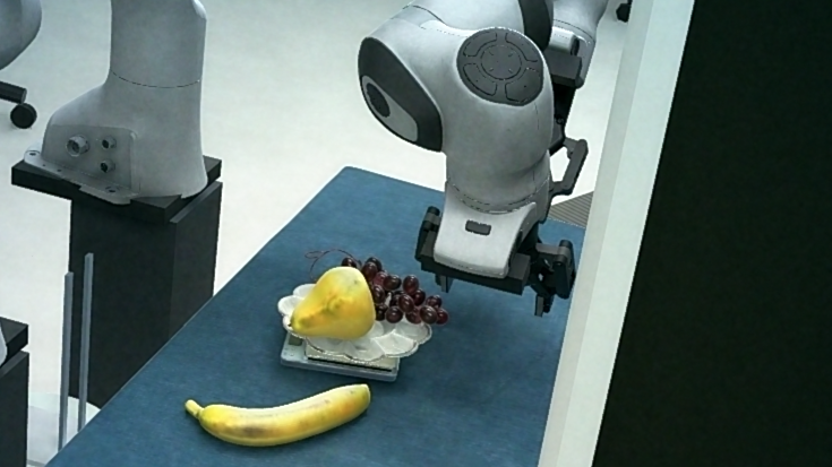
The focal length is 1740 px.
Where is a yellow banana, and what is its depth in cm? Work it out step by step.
Location: (255, 427)
Opposite edges: (201, 425), (363, 410)
Apparent size = √((363 - 201)² + (425 - 410)²) = 163 px
Actual size ≈ 16.8 cm
Distance = focal length · actual size / apparent size = 1740 · 16.8 / 163 = 179.3 cm
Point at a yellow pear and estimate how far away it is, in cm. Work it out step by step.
Location: (335, 316)
Opposite edges: (317, 336), (365, 280)
Apparent size = √((365 - 317)² + (336 - 280)²) = 74 px
Actual size ≈ 7.8 cm
Distance = focal length · actual size / apparent size = 1740 · 7.8 / 74 = 183.4 cm
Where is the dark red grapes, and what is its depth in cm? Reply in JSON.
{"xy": [399, 303], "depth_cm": 187.2}
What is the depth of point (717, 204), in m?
0.831
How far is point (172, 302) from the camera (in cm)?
216.2
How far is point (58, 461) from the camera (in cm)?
163.0
